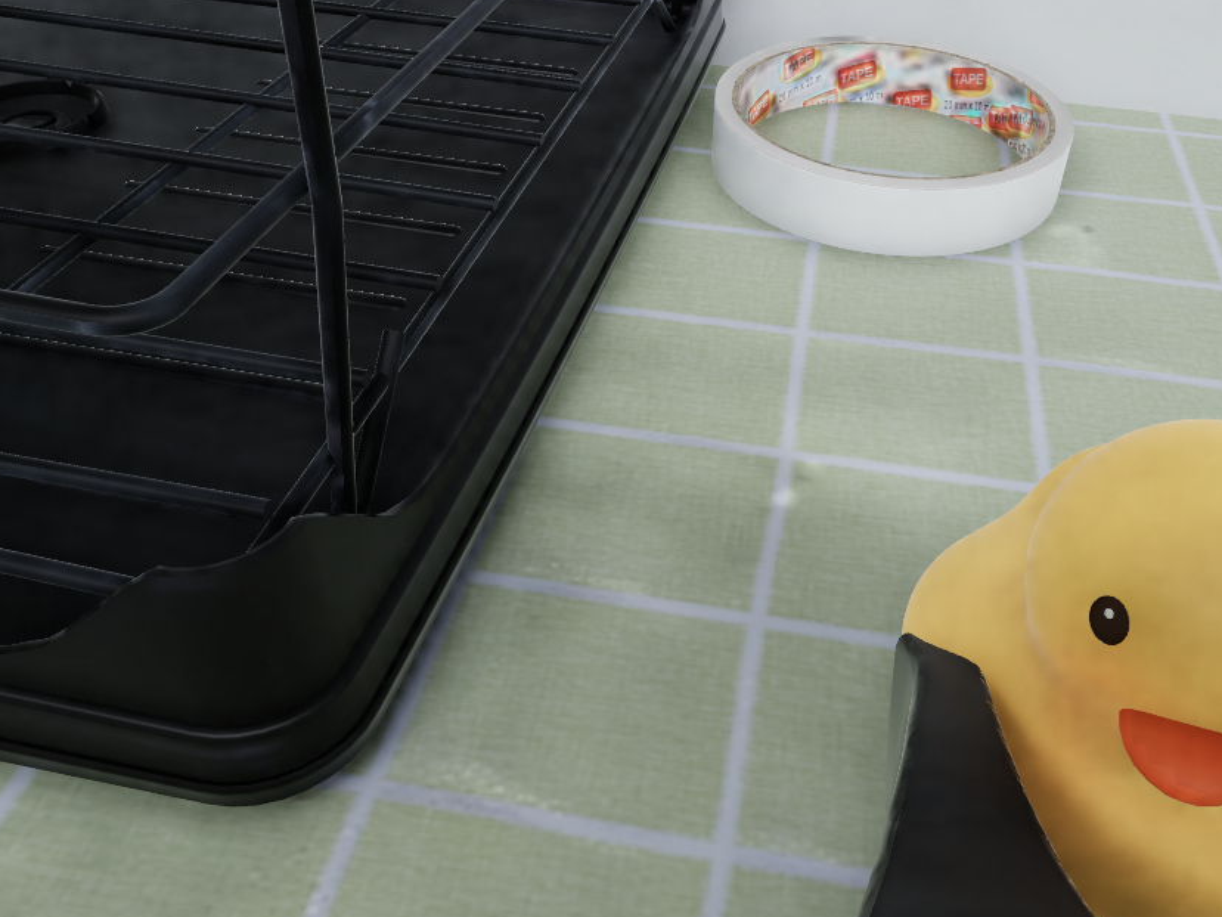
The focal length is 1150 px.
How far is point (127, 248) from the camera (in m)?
0.24
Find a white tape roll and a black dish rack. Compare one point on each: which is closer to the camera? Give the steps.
White tape roll: pixel (1001, 211), depth ≈ 26.4 cm
Black dish rack: pixel (163, 554), depth ≈ 17.0 cm
Compare the depths: 17.0 < 26.4
Answer: black dish rack
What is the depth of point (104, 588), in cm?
13.7
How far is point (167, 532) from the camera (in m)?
0.17
